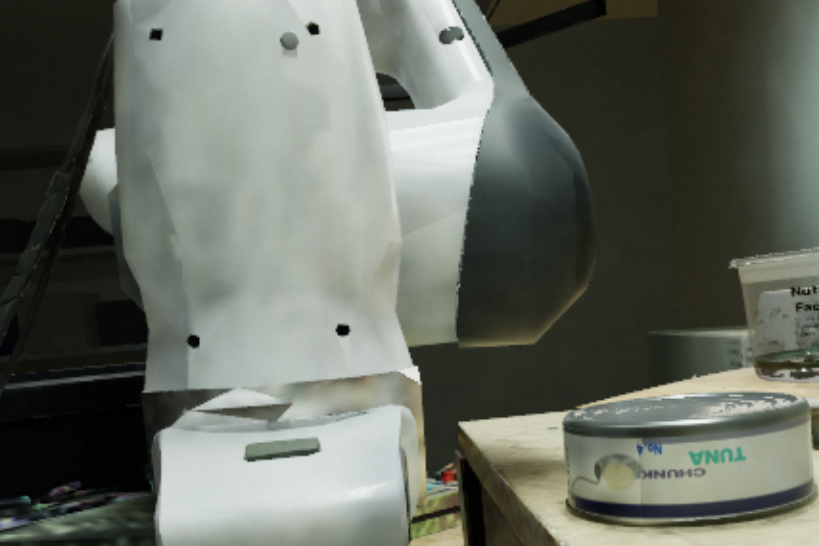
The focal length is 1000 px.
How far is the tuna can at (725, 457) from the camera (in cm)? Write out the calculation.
Physical size ≈ 8.1 cm
Opposite edges: (566, 467), (812, 453)
Size in the image = √((812 - 566)² + (467 - 453)²) = 246 px
Depth = focal length · physical size / size in the image = 1000 · 8.1 / 246 = 32.9 cm
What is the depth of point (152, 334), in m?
0.31
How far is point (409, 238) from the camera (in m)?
0.37
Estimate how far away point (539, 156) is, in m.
0.38
